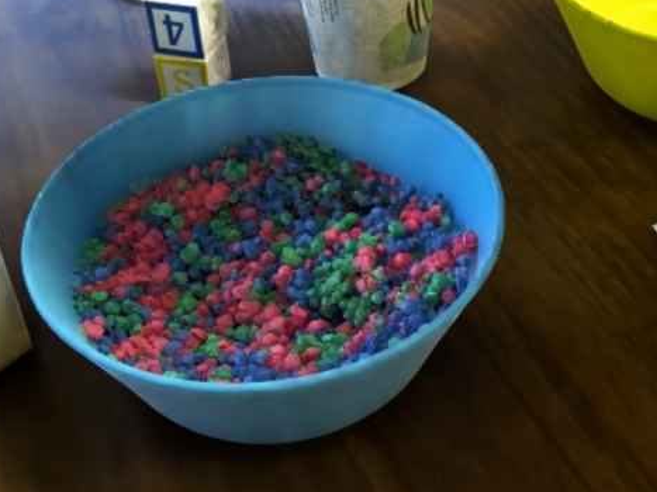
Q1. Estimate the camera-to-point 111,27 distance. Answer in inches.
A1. The camera is 25.7 inches from point 111,27.

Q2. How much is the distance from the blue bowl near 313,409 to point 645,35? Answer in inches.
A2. The distance is about 8.9 inches.

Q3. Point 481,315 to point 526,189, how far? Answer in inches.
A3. Somewhere around 3.3 inches.

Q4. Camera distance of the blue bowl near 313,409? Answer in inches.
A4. Estimated at 14.6 inches.

